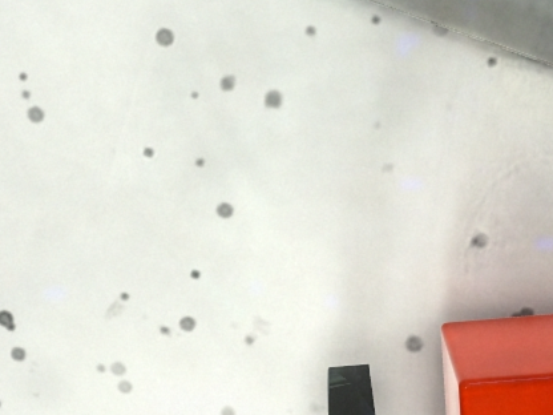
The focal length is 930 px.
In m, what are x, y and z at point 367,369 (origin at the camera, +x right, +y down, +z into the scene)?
(0.015, 0.027, 0.155)

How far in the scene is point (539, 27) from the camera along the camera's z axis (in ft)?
0.530

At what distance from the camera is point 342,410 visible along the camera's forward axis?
0.143 metres

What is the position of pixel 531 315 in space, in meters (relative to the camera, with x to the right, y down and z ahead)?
(0.049, 0.021, 0.175)

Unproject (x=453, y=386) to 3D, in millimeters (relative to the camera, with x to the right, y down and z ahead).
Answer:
(31, 31, 159)

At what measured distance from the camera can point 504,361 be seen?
15.6 cm

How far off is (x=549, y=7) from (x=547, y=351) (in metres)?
0.060

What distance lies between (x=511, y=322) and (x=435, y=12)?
0.194ft

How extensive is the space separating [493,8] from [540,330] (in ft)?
0.191

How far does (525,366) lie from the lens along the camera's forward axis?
0.503ft

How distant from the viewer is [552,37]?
16.2 cm

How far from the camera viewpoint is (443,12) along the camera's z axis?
6.40 inches

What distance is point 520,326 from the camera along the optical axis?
0.560ft

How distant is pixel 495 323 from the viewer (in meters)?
0.173

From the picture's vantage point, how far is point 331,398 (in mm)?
147
